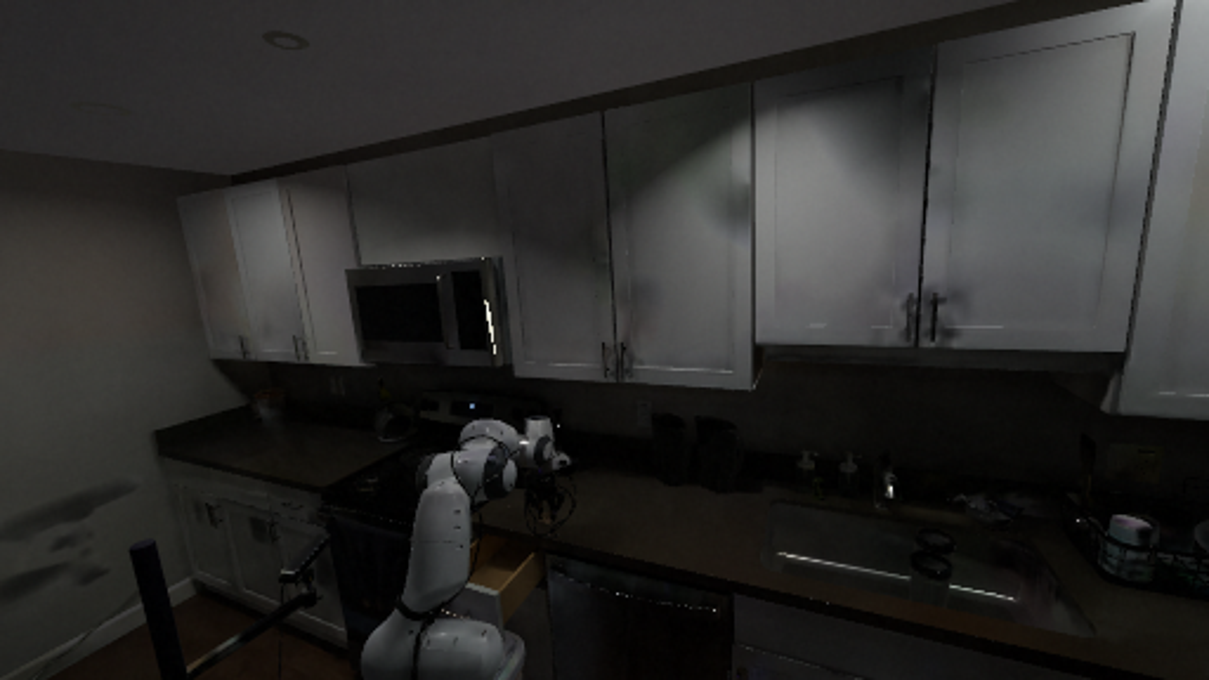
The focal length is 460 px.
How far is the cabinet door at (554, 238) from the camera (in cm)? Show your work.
True size ≈ 91.4 cm
Endpoints: (545, 122), (567, 379)
Apparent size = sqrt((567 - 545)^2 + (379 - 122)^2) = 258 px
Distance = focal length * true size / apparent size = 460 * 91.4 / 258 = 163.0 cm
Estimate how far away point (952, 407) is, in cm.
152.5
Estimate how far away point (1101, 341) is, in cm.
110.8
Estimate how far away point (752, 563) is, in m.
1.339
